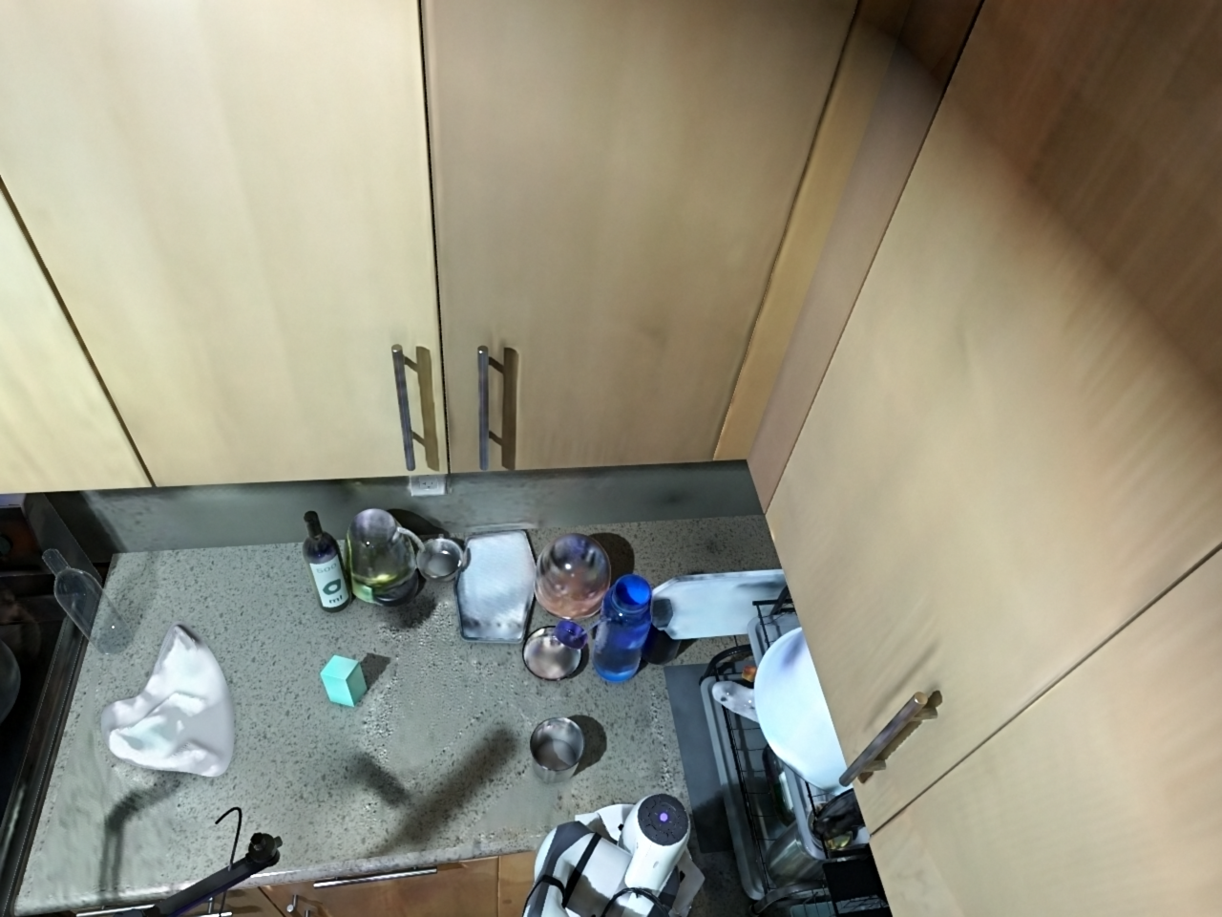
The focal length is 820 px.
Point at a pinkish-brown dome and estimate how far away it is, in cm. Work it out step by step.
Position in the image: (570, 560)
Opposite edges: (535, 570), (609, 583)
Apparent size = sqrt((609 - 535)^2 + (583 - 570)^2) = 75 px
Actual size: about 14.7 cm
Depth = focal length * actual size / apparent size = 820 * 14.7 / 75 = 160.7 cm
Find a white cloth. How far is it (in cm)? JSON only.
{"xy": [181, 693], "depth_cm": 145.0}
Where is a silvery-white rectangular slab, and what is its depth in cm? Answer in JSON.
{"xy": [491, 604], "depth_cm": 163.8}
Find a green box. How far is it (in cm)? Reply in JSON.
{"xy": [342, 679], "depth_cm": 139.6}
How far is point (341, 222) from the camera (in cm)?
79.1
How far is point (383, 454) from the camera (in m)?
1.054
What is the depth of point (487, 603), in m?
1.639
